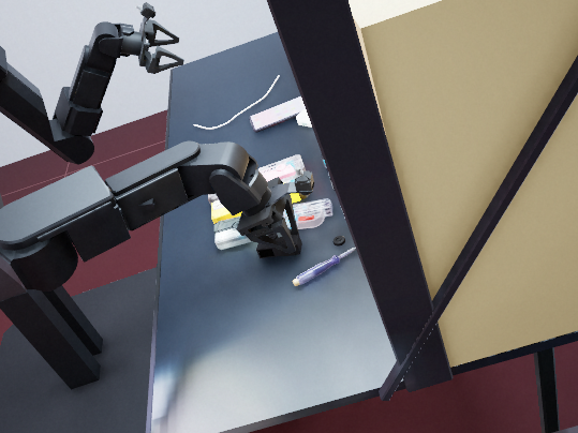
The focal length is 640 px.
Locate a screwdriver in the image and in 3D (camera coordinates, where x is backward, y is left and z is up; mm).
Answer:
(335, 258), at (-1019, -73, -67)

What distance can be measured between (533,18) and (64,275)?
0.69 meters

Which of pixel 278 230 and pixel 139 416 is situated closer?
pixel 278 230

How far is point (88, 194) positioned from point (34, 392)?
1.05 metres

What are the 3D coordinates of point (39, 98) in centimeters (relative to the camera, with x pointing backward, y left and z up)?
(-152.7, 59.9, 28.4)

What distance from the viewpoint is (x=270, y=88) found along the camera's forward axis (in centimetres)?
153.7

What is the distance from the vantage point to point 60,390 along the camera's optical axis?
1.70m

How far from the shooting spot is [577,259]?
735mm

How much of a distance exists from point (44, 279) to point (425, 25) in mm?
631

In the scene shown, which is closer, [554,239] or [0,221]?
[554,239]

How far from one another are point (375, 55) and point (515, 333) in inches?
17.00

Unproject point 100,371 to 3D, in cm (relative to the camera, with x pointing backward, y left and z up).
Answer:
(-170.7, 50.3, -41.3)

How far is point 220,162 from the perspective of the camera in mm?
949

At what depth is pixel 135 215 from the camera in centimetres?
94.9

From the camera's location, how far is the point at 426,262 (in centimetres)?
70.8

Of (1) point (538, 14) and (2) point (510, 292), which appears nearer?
(1) point (538, 14)

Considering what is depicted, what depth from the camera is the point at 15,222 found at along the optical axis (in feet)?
2.84

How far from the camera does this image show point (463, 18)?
540 millimetres
